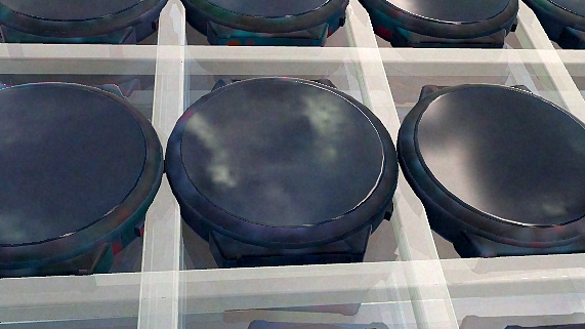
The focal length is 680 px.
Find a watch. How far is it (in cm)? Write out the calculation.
Position in the image: (276, 187)
Edges: (166, 174), (398, 169)
Apparent size = sqrt((398 - 166)^2 + (174 - 169)^2) = 232 px
Actual size: about 5.2 cm
Depth = focal length * actual size / apparent size = 680 * 5.2 / 232 = 15.2 cm
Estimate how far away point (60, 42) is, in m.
0.18
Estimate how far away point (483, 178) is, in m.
0.16
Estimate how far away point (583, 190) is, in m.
0.16
